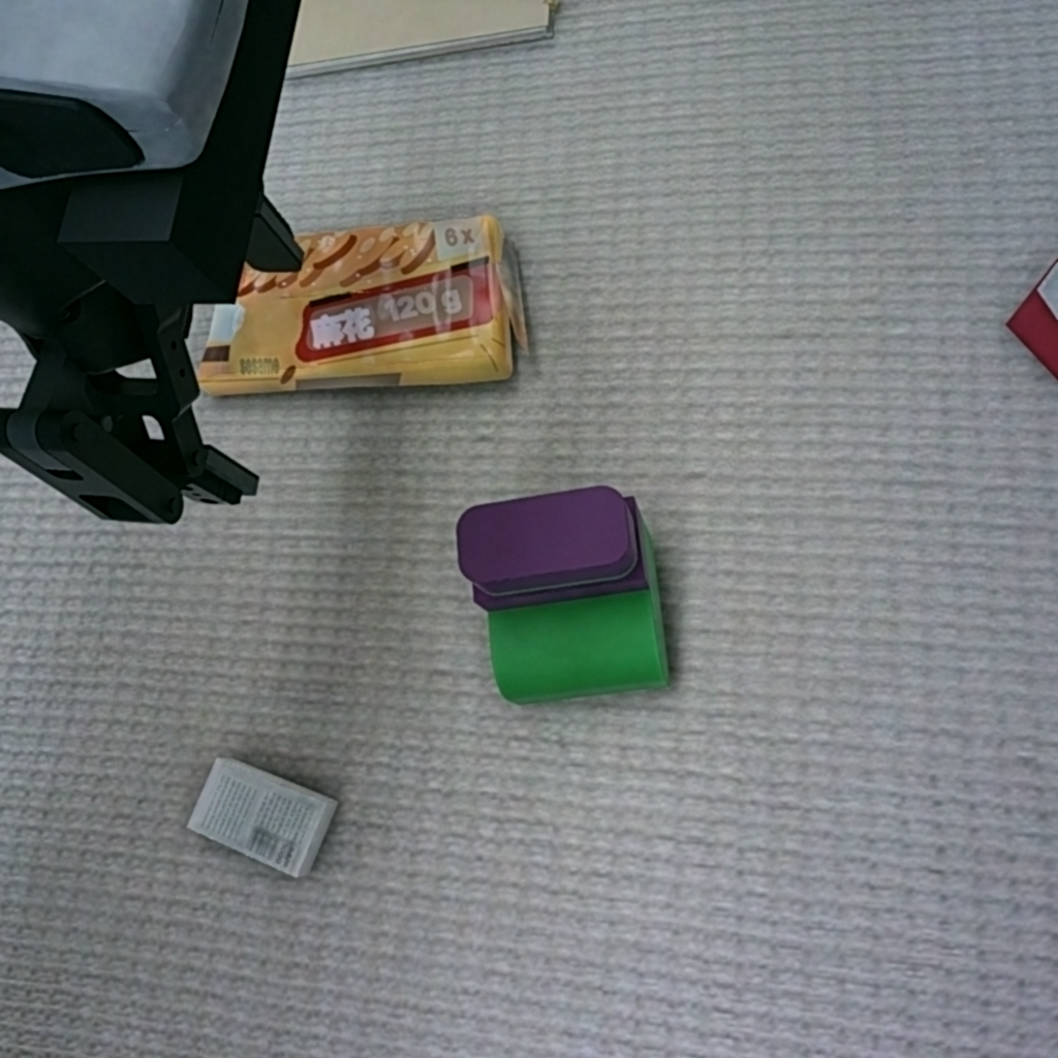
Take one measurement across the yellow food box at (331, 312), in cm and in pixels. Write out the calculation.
True size ≈ 15.0 cm
Endpoints: (211, 323), (520, 295)
Size in pixels = √((520 − 211)² + (323 − 295)²) = 310 px
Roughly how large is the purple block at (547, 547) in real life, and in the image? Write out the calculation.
True size ≈ 6.6 cm
Endpoints: (457, 561), (642, 534)
Size in pixels = √((642 − 457)² + (561 − 534)²) = 187 px
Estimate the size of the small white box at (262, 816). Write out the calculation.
True size ≈ 5.5 cm
Endpoints: (201, 791), (322, 841)
Size in pixels = √((322 − 201)² + (841 − 791)²) = 131 px
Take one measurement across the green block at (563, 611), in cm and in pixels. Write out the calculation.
True size ≈ 6.5 cm
Endpoints: (487, 621), (659, 599)
Size in pixels = √((659 − 487)² + (621 − 599)²) = 173 px
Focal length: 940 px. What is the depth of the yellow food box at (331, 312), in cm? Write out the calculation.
Depth = focal length × true size ÷ size in pixels = 940 × 15.0 ÷ 310 = 45.5 cm
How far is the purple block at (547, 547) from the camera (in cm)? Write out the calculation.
Depth = focal length × true size ÷ size in pixels = 940 × 6.6 ÷ 187 = 33.2 cm
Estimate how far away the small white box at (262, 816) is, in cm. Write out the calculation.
Depth = focal length × true size ÷ size in pixels = 940 × 5.5 ÷ 131 = 39.5 cm
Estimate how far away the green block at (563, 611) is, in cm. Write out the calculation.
Depth = focal length × true size ÷ size in pixels = 940 × 6.5 ÷ 173 = 35.3 cm
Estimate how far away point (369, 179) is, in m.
0.474
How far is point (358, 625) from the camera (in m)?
0.413
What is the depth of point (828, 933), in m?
0.337
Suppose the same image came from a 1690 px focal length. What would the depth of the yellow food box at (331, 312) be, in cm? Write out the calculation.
Depth = focal length × true size ÷ size in pixels = 1690 × 15.0 ÷ 310 = 81.8 cm
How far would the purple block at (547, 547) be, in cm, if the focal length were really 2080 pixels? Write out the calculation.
Depth = focal length × true size ÷ size in pixels = 2080 × 6.6 ÷ 187 = 73.4 cm
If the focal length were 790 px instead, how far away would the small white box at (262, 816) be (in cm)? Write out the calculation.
Depth = focal length × true size ÷ size in pixels = 790 × 5.5 ÷ 131 = 33.2 cm
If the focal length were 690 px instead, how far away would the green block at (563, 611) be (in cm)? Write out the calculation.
Depth = focal length × true size ÷ size in pixels = 690 × 6.5 ÷ 173 = 25.9 cm
